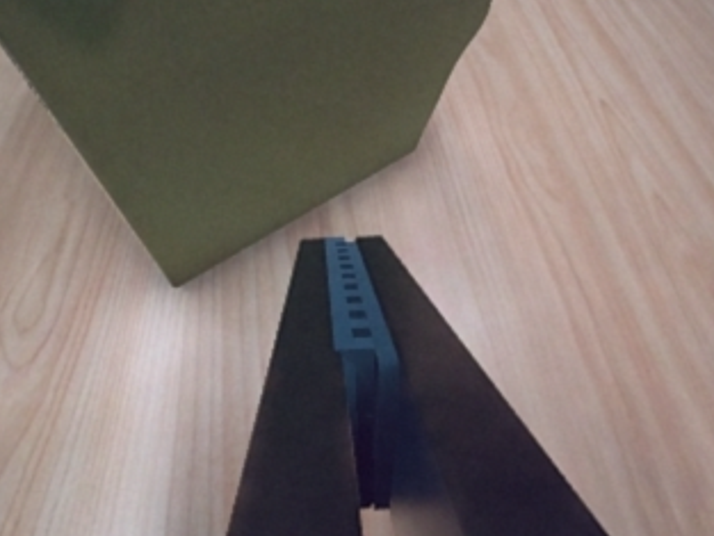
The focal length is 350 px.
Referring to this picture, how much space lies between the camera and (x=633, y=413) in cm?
14.6

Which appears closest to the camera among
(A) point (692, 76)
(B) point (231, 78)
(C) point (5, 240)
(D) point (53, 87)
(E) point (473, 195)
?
(D) point (53, 87)

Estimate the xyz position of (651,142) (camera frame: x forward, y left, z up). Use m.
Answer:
(0.234, -0.175, 0.075)

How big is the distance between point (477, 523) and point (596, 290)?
0.184 m

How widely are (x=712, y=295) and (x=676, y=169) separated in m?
0.083

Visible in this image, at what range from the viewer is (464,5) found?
0.130 metres

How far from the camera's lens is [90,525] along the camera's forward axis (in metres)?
0.094

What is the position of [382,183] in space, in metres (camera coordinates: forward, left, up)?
(0.179, -0.010, 0.042)

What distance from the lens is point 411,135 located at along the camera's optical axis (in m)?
0.176

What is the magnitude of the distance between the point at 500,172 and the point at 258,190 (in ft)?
0.446

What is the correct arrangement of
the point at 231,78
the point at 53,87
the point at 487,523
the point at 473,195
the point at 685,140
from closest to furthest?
1. the point at 487,523
2. the point at 53,87
3. the point at 231,78
4. the point at 473,195
5. the point at 685,140

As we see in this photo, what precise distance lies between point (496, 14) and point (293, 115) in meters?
0.250

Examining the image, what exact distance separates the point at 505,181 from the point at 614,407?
0.376ft

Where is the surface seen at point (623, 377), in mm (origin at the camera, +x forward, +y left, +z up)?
(153, -107, -46)

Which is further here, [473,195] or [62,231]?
[473,195]

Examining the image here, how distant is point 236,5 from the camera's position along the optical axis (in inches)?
2.88

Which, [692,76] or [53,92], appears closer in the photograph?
[53,92]

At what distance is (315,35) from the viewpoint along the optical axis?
0.093 meters

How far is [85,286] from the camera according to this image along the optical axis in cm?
12.6

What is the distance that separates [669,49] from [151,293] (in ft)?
1.298

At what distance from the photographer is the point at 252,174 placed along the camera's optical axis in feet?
0.378

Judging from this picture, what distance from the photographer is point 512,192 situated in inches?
7.58

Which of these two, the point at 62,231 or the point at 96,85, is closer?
the point at 96,85
